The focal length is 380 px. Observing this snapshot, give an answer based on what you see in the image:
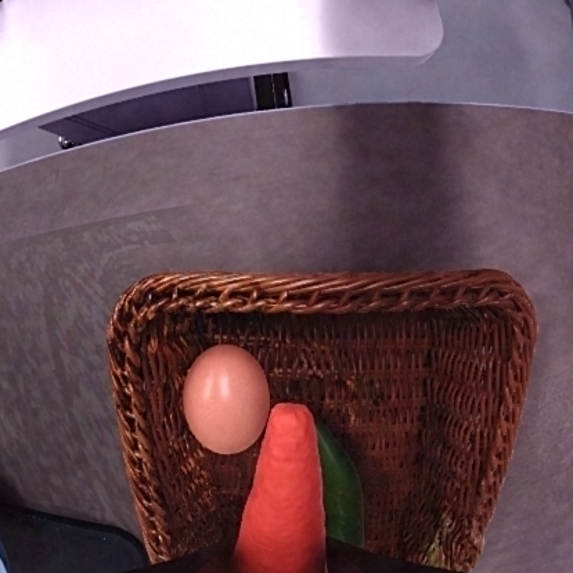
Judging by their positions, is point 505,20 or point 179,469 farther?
point 505,20

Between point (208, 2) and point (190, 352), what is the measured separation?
0.21 metres

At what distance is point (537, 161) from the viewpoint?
8.30 inches

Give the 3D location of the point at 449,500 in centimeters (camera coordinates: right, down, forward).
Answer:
(10.5, 13.6, 20.1)

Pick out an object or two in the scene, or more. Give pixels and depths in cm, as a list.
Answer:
- egg (237,386): 16.7 cm

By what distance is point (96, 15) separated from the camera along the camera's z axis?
177mm

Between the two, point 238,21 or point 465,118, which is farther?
point 465,118

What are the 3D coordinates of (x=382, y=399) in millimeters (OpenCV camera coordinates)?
(58, 67, 215)

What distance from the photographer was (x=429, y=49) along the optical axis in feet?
0.62

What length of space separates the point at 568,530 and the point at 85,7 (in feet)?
2.09

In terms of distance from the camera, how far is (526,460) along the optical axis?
0.818ft

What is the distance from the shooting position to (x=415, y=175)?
21.0 cm

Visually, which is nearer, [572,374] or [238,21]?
[238,21]

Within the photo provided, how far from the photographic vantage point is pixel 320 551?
110mm

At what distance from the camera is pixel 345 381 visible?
0.21m

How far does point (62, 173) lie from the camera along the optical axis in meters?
0.20

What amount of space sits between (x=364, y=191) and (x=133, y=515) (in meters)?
0.29

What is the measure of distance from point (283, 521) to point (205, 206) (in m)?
0.17
